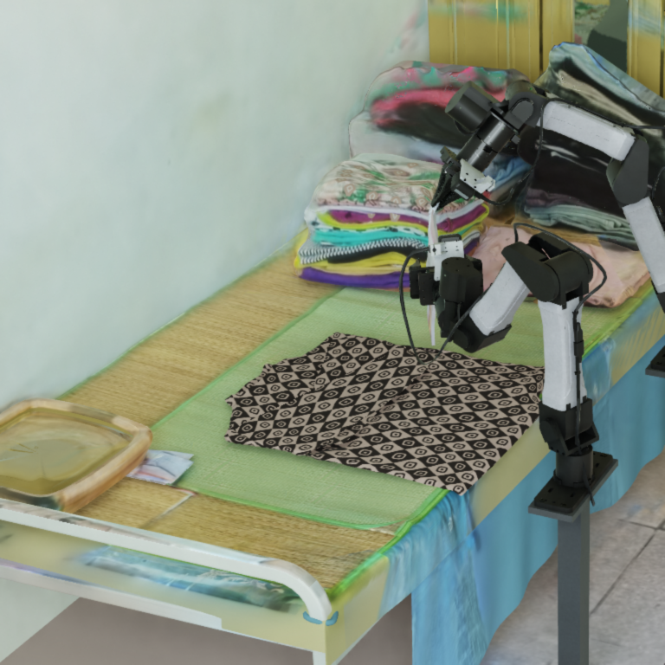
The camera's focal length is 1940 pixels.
Operator: I want to know how far the surface at x=403, y=184 is from the camera.
Options: 7.00 m | 11.92 m | 4.11 m
Robot: 4.11 m
Operator: I want to know how far the surface at x=333, y=197 is from the camera.
Options: 7.26 m | 12.82 m | 4.12 m
Robot: 4.12 m
Operator: I want to know how far the surface at x=601, y=36 is from the camera.
Options: 4.51 m | 8.12 m | 26.37 m | 14.63 m
Robot: 4.51 m
Operator: I want to know how far the surface at x=555, y=286 is from the camera.
Options: 7.47 m | 3.13 m | 4.83 m | 11.54 m
Robot: 3.13 m
Operator: I want to know how far the surface at x=582, y=411 is from the camera.
Options: 3.25 m | 11.81 m | 7.69 m | 5.00 m
Robot: 3.25 m
Operator: I want to know how far the surface at x=617, y=274 is from the camera.
Options: 4.07 m | 2.39 m | 6.93 m | 1.40 m
Robot: 4.07 m
